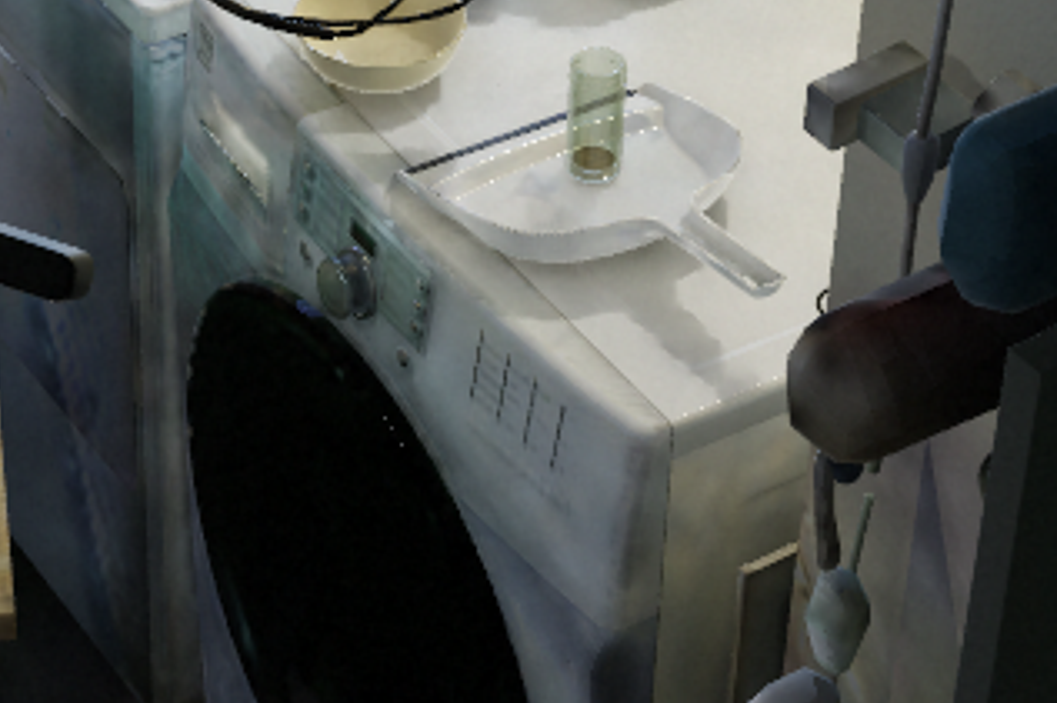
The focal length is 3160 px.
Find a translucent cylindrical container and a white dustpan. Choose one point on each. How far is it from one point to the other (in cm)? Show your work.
Translucent cylindrical container: pixel (601, 128), depth ~ 245.1 cm
White dustpan: pixel (501, 188), depth ~ 247.6 cm
Offset across the image ~ 9.0 cm
Depth offset = 247.6 - 245.1 = 2.5 cm
Distance = sqrt(offset across the image**2 + depth offset**2) = sqrt(9.0**2 + 2.5**2) = 9.3 cm
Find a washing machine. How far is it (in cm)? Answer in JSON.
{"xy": [385, 591], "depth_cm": 253.9}
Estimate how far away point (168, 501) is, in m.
3.161
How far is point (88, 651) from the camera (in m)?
3.490
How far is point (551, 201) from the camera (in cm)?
246.2
